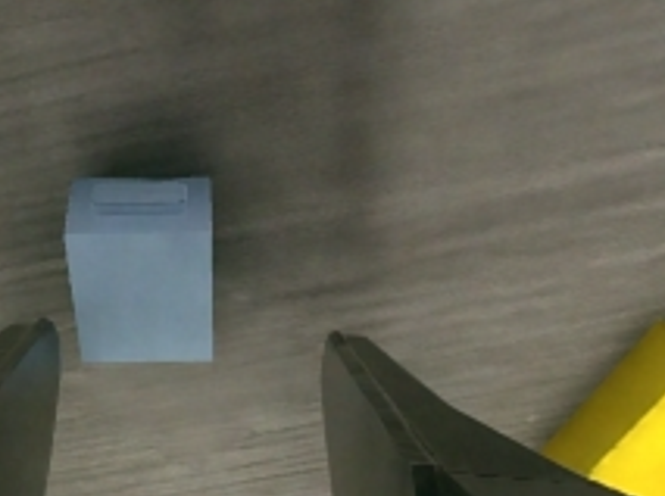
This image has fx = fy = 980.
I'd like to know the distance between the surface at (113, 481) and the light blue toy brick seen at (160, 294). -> The segment joining the surface at (113, 481) and the light blue toy brick seen at (160, 294) has a length of 6.1 centimetres.
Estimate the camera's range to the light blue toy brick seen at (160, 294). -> The light blue toy brick seen at (160, 294) sits 14.0 centimetres from the camera.
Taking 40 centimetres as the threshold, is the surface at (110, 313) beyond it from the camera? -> No.
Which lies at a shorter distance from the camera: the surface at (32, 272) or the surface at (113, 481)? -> Of the surface at (32, 272) and the surface at (113, 481), the shallower in depth is the surface at (32, 272).
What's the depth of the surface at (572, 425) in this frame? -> The estimated depth of the surface at (572, 425) from the camera is 18.3 centimetres.
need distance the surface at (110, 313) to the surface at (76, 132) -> The vector from the surface at (110, 313) to the surface at (76, 132) has a length of 2.6 centimetres.
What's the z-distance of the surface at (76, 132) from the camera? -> The distance between the camera and the surface at (76, 132) comes out to 13.9 centimetres.
